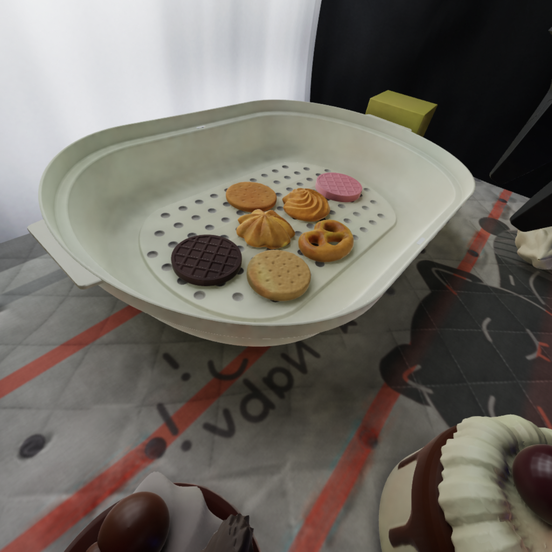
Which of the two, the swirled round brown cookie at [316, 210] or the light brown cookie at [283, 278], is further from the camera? the swirled round brown cookie
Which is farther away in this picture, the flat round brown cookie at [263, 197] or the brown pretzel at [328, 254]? the flat round brown cookie
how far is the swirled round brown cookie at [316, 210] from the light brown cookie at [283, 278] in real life 87 mm
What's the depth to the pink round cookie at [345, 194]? 278 mm
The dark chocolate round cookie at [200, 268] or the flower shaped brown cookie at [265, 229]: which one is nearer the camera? the dark chocolate round cookie
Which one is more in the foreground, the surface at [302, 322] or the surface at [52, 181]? the surface at [302, 322]
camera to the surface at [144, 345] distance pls 160 mm
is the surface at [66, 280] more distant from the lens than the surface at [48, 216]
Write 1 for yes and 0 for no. 1
